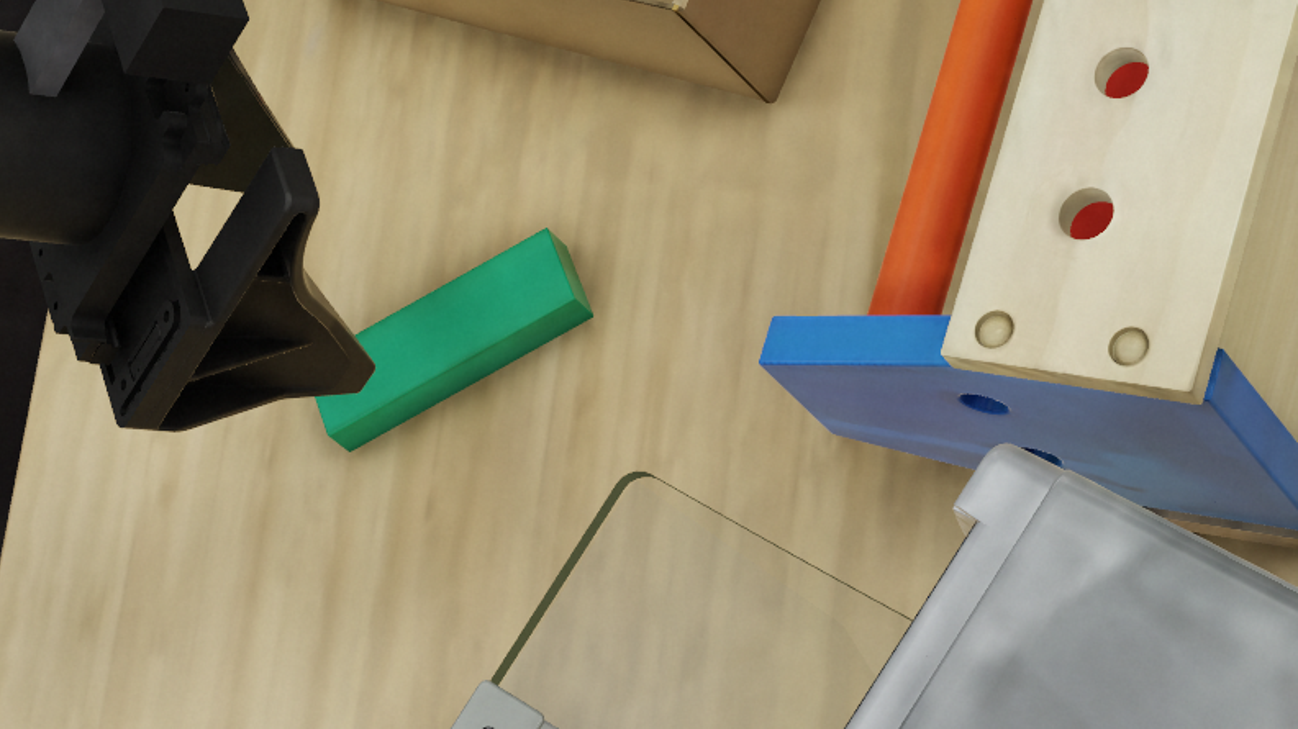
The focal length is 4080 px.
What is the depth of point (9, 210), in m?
1.108
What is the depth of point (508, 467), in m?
1.249
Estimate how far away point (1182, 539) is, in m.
0.871
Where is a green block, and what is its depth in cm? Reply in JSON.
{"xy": [435, 351], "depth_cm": 126.1}
